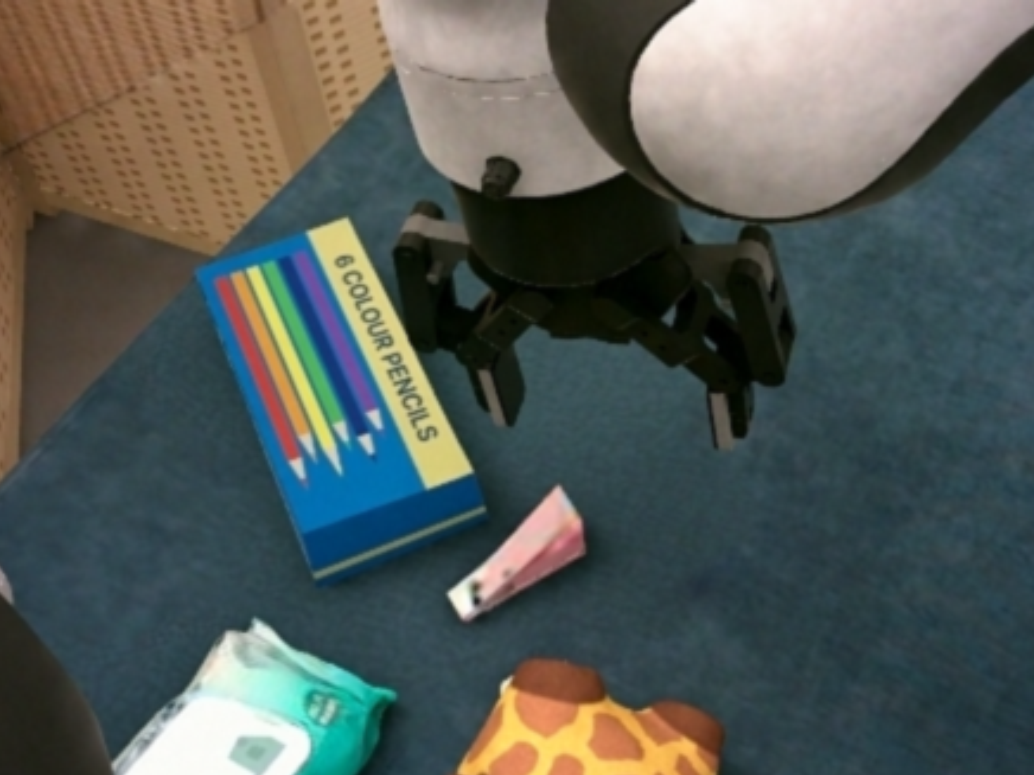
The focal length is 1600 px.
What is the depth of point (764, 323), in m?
0.57
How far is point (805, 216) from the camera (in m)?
0.38
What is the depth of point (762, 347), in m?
0.58
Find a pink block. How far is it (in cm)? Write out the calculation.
Pixel: (549, 548)
Edge pixels: (463, 625), (578, 513)
Apparent span = √((578 - 463)² + (625 - 513)²) = 161 px
Physical span ≈ 8.6 cm
Depth = focal length · physical span / apparent span = 1600 · 8.6 / 161 = 85.5 cm
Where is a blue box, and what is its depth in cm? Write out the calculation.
Pixel: (335, 375)
Edge pixels: (256, 429), (419, 365)
Apparent span = √((419 - 256)² + (429 - 365)²) = 175 px
Physical span ≈ 9.7 cm
Depth = focal length · physical span / apparent span = 1600 · 9.7 / 175 = 88.7 cm
